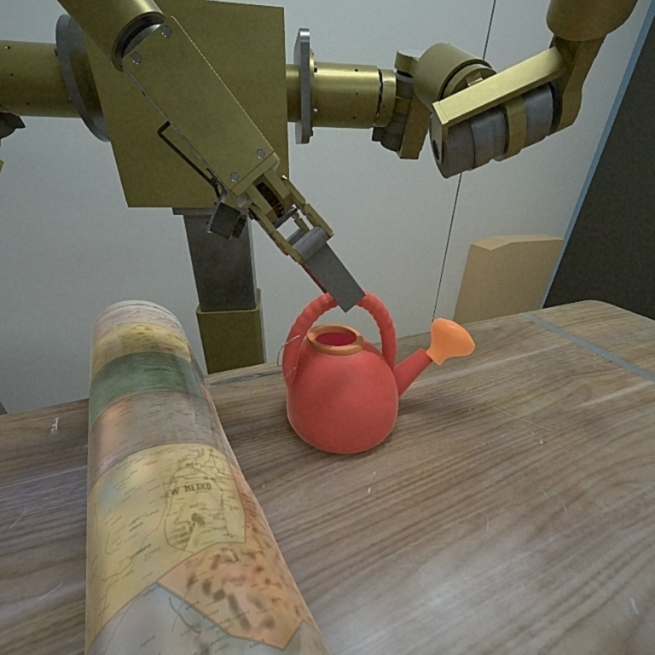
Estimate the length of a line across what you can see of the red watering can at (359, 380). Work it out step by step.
True span ≈ 14.4 cm
Edge pixels: (297, 317), (396, 417)
Span in pixels = √((396 − 297)² + (417 − 317)²) = 141 px
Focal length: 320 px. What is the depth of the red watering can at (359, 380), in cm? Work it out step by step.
Depth = focal length × true span ÷ span in pixels = 320 × 14.4 ÷ 141 = 32.7 cm
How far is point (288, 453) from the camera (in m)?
0.319
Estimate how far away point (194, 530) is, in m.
0.163
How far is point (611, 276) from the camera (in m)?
1.615
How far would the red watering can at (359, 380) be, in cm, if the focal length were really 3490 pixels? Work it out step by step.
Depth = focal length × true span ÷ span in pixels = 3490 × 14.4 ÷ 141 = 356.4 cm
